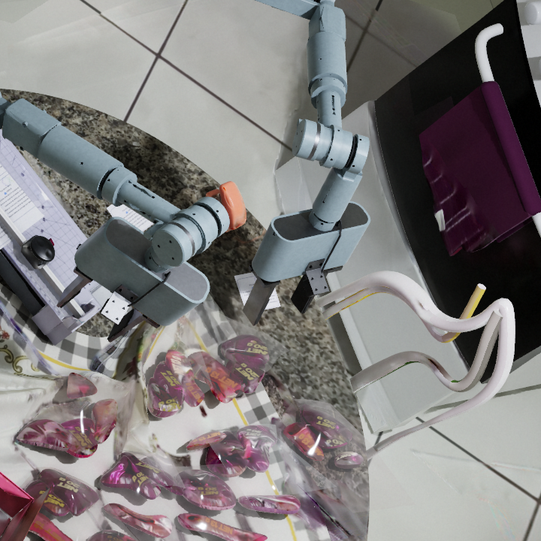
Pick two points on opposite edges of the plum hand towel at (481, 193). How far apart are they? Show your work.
Real size: about 22.8 cm
Opposite edges: (451, 109), (499, 241)
Apparent size = sqrt((499 - 451)^2 + (241 - 109)^2) = 140 px
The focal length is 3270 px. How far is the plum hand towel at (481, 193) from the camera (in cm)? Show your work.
Distance = focal length * real size / apparent size = 3270 * 22.8 / 140 = 532.5 cm
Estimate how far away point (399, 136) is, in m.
5.437
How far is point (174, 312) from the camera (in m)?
4.159
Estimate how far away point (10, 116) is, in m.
4.079
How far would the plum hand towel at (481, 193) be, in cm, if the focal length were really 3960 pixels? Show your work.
Distance = focal length * real size / apparent size = 3960 * 22.8 / 140 = 644.9 cm
